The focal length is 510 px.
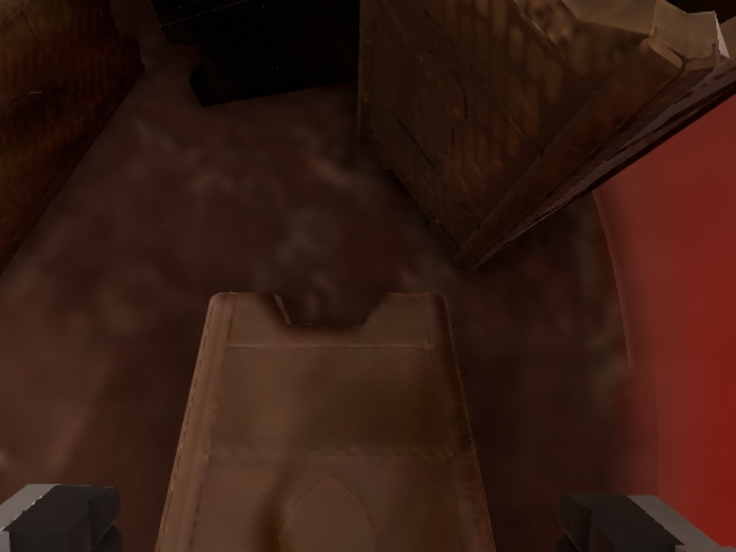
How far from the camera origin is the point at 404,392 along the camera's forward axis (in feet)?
0.39

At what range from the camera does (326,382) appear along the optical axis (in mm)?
119

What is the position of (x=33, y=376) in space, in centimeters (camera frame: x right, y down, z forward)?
(-11.9, 3.6, 16.8)

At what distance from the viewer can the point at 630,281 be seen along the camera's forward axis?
195mm

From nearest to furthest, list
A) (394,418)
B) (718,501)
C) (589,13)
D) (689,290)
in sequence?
(589,13)
(394,418)
(718,501)
(689,290)

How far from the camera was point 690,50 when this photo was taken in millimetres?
79

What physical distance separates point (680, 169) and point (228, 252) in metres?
0.16

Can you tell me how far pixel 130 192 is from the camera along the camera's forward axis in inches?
7.56

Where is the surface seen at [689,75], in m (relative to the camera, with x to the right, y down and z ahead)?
(0.046, -0.029, 0.079)

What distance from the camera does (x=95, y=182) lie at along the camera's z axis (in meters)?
0.19

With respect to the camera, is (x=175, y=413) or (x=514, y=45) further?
(x=175, y=413)

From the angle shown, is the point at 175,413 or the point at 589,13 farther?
the point at 175,413

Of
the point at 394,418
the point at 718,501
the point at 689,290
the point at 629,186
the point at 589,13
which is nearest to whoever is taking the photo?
the point at 589,13

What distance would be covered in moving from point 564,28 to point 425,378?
0.250 feet

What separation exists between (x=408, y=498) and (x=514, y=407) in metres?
0.09

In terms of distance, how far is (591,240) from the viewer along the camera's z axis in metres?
0.20

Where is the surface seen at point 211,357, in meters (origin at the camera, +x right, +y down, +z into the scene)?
(-0.038, 0.020, 0.118)

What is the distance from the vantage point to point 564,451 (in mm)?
183

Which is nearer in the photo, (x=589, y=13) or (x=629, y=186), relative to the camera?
(x=589, y=13)

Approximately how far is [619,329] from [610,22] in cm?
13.6

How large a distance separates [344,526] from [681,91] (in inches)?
3.89

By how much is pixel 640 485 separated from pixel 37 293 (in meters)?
0.22

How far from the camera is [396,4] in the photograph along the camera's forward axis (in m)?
0.14
